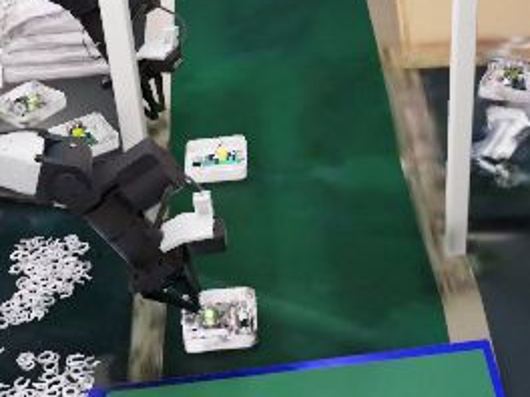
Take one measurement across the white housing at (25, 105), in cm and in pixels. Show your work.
Physical span ≈ 11.5 cm
Endpoints: (1, 118), (57, 90)
Span in pixels = √((57 − 1)² + (118 − 90)²) = 63 px
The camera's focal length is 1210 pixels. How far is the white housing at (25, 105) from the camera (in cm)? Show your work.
Distance from the camera = focal length × physical span / span in pixels = 1210 × 11.5 / 63 = 220.9 cm
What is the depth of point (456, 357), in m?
1.520
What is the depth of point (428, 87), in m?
2.054
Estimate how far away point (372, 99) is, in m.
2.053
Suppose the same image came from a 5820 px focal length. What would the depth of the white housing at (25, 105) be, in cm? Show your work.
Distance from the camera = focal length × physical span / span in pixels = 5820 × 11.5 / 63 = 1062.4 cm
